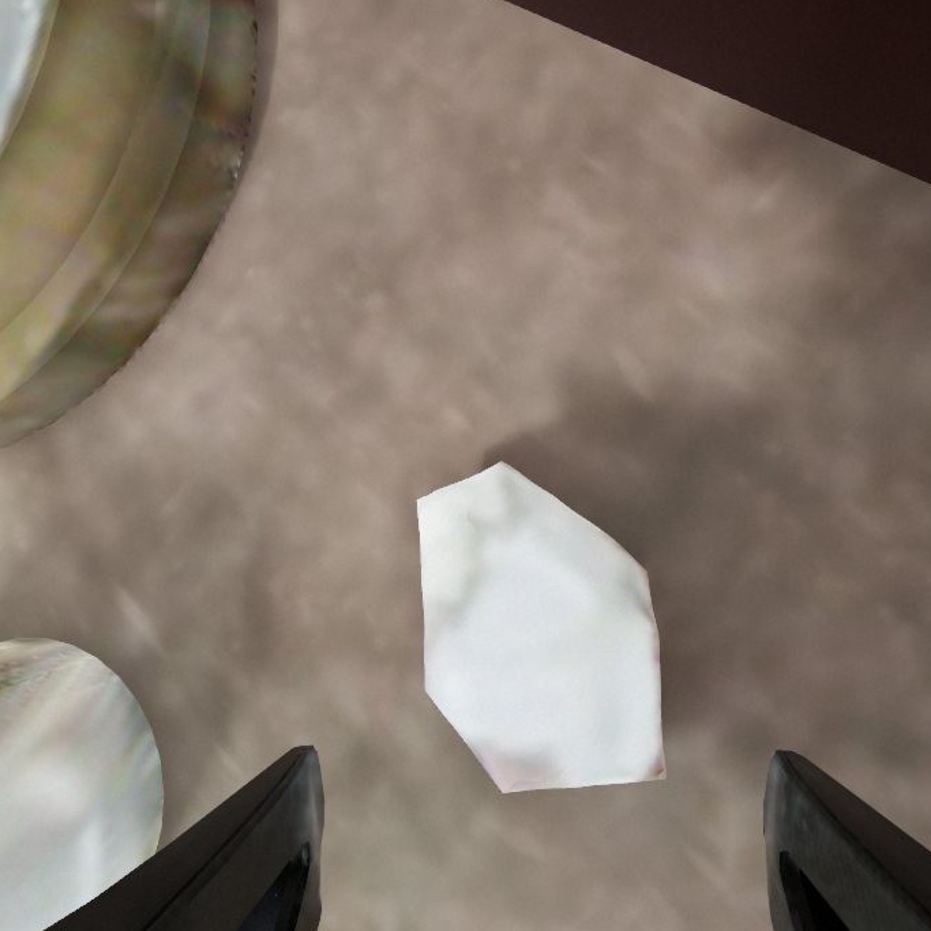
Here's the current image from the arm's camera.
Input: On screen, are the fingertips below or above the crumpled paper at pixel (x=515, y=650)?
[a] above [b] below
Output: [b] below
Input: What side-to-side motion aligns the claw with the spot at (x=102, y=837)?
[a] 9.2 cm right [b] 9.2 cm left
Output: [b] 9.2 cm left
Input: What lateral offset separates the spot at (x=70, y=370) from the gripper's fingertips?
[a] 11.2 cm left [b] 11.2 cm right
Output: [a] 11.2 cm left
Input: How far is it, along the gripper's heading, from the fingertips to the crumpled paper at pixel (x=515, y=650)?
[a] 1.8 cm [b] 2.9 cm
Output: [a] 1.8 cm
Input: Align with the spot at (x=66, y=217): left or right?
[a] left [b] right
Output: [a] left
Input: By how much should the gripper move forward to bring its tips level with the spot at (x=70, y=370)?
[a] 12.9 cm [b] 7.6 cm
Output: [b] 7.6 cm
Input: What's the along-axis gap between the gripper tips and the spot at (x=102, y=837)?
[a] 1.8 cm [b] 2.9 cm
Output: [b] 2.9 cm
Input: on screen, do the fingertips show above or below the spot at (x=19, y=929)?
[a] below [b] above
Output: [b] above
